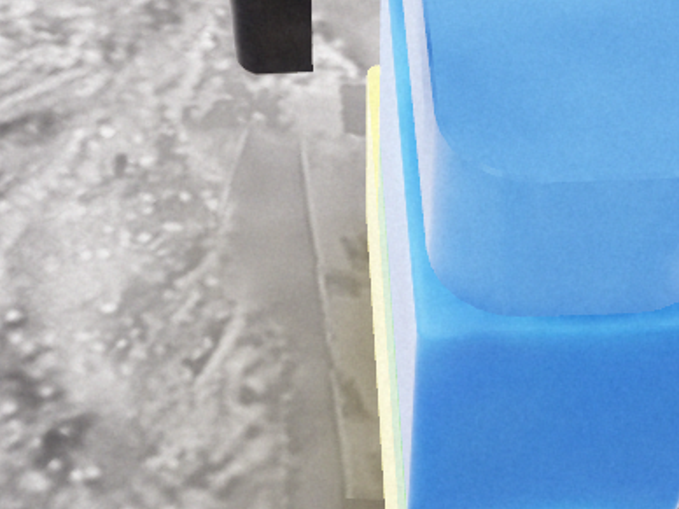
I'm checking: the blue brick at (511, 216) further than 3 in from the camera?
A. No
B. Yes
B. Yes
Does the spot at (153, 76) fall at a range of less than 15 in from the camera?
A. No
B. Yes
B. Yes
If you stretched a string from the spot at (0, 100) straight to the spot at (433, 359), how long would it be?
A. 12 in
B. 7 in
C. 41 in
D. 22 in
B. 7 in
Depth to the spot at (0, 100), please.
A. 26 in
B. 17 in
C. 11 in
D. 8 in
C. 11 in
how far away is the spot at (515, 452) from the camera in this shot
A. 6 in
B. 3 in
A. 6 in
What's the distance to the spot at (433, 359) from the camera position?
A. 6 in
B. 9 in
A. 6 in
